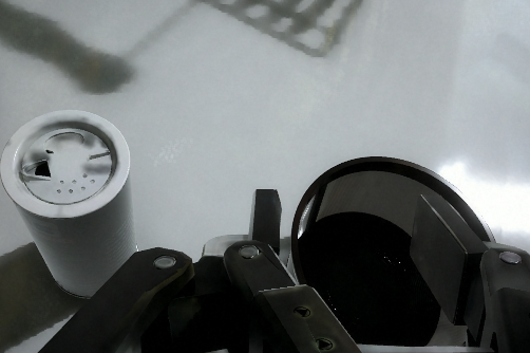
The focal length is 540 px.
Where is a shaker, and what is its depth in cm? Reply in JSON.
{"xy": [73, 178], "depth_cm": 17.4}
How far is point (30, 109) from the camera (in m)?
0.282
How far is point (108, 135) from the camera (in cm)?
18.1
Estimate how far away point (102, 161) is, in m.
0.178
